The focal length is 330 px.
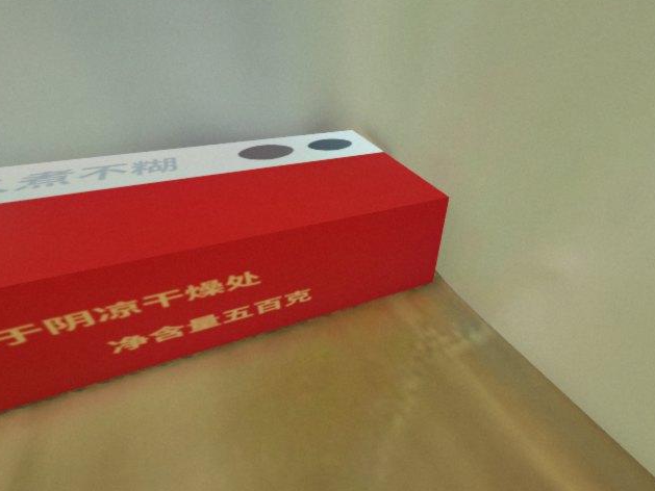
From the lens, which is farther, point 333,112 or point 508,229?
point 333,112

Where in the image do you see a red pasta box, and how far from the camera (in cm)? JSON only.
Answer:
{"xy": [39, 291], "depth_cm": 6.6}

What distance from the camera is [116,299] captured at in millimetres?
73

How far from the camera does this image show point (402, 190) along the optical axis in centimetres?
9.7

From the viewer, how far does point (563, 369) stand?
8.2cm

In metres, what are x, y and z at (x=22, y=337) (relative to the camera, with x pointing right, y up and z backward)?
(-0.062, -0.019, -0.070)

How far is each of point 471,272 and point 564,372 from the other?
35 millimetres

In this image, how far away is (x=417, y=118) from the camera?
125 mm

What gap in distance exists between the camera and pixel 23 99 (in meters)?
0.107

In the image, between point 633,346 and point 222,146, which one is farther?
point 222,146

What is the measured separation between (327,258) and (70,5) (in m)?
0.104

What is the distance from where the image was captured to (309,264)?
89 mm

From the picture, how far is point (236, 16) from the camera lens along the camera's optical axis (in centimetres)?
11.2

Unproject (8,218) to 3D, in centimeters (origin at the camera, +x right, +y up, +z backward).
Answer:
(-7.6, 0.6, -8.1)

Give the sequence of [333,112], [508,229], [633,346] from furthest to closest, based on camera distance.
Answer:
[333,112] → [508,229] → [633,346]

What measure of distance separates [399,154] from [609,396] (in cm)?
10.5

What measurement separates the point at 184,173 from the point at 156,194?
1.4cm

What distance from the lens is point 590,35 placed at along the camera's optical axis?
0.194 ft
